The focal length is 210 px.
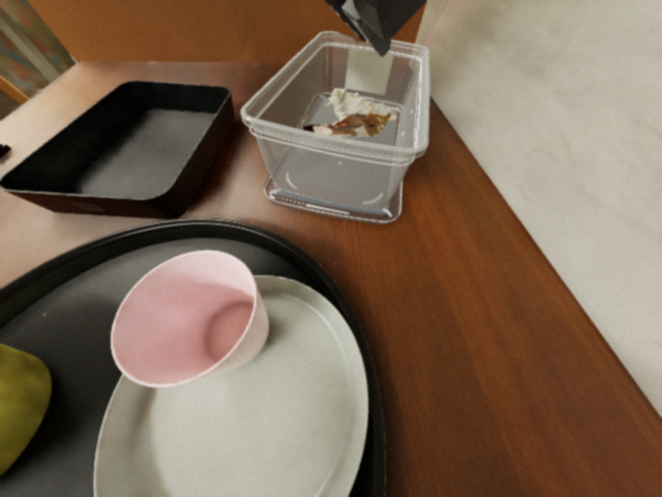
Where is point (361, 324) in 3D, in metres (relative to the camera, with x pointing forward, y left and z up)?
(0.206, -0.031, -0.076)

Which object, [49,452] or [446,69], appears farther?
[446,69]

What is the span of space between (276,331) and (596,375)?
30.2 centimetres

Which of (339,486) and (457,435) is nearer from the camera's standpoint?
(339,486)

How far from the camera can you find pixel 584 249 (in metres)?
0.221

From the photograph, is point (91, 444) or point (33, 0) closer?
point (91, 444)

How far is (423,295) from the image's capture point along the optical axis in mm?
225

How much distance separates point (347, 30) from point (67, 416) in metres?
0.767

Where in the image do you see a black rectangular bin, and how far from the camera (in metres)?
(136, 138), 0.338 metres

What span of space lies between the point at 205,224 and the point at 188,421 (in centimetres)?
18.0

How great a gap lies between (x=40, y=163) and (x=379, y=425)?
46.8 centimetres

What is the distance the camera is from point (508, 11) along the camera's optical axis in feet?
0.938

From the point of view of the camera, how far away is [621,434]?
17.1 centimetres

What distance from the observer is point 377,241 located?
25.8 cm

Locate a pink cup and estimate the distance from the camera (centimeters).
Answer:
(157,348), 13.1 centimeters

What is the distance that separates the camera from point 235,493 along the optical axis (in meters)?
0.139

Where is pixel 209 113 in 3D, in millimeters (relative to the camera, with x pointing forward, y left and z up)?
(386, 228, 253)

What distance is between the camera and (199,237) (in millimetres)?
244

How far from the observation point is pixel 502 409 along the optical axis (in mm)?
176
